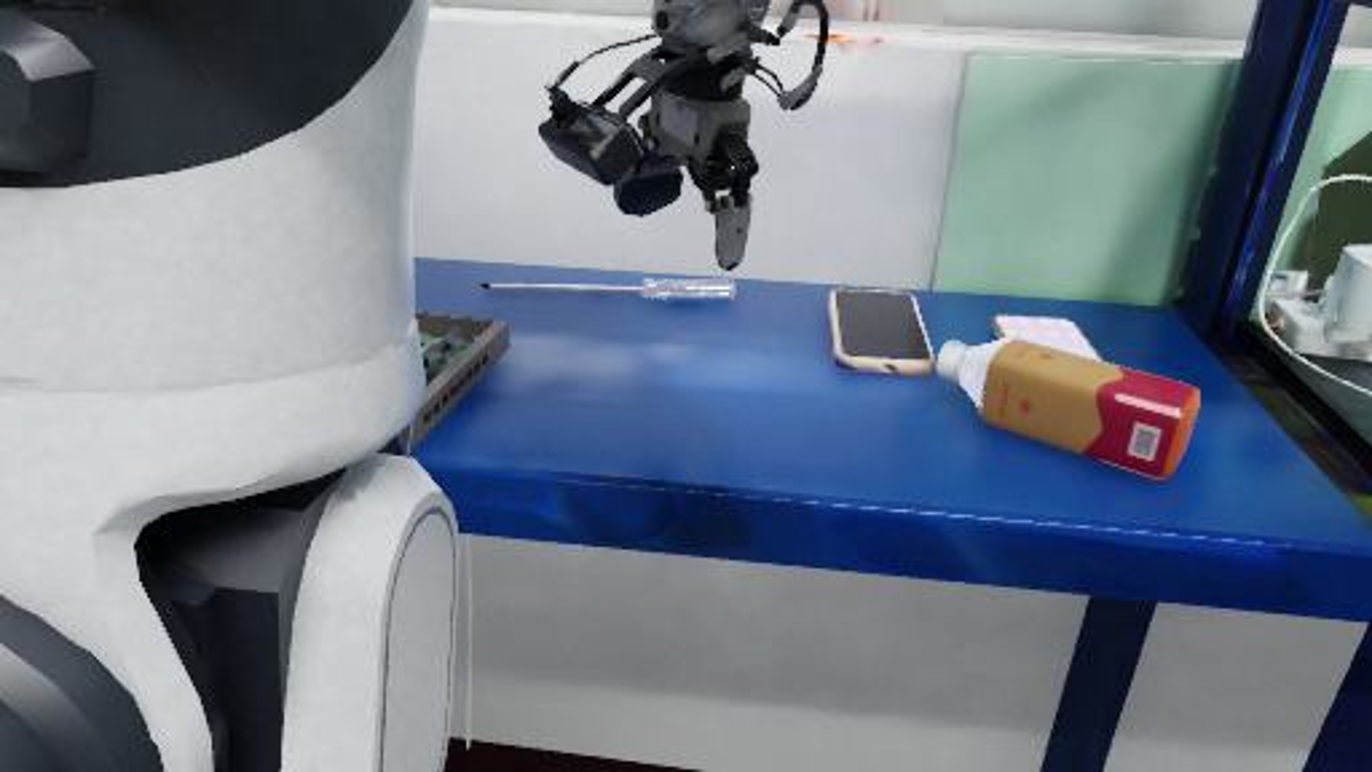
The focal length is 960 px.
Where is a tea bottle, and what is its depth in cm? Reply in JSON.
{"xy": [1078, 414], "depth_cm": 67.1}
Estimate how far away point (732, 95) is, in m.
0.656
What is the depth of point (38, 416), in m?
0.303
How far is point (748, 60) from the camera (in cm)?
62.8
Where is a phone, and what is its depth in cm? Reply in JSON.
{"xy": [882, 347], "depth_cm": 81.2}
